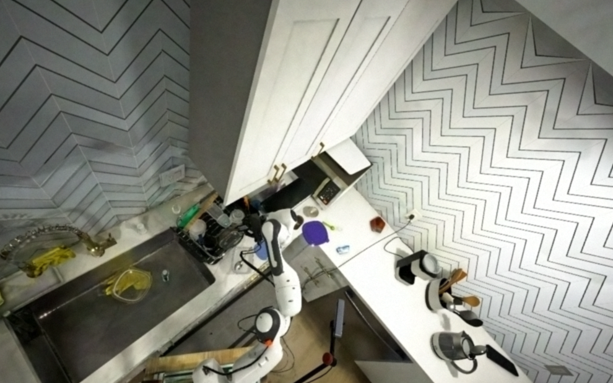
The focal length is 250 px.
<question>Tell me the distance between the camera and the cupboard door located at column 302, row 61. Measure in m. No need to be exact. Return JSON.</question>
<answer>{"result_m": 0.7}</answer>
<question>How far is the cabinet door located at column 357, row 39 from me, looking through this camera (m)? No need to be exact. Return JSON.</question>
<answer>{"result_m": 0.8}</answer>
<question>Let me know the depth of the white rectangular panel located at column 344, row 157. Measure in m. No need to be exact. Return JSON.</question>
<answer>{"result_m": 1.7}</answer>
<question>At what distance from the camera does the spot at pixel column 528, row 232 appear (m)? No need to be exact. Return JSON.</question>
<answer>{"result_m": 1.4}</answer>
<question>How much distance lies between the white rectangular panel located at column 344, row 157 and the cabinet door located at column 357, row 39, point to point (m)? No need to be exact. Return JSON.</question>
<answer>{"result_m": 0.9}</answer>
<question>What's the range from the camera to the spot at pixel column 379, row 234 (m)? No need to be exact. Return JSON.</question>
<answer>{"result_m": 2.0}</answer>
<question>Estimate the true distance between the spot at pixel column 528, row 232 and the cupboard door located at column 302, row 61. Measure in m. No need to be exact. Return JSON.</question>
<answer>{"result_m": 1.5}</answer>
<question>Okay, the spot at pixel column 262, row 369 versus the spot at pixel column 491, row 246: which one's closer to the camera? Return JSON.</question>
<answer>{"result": "spot at pixel column 262, row 369"}</answer>
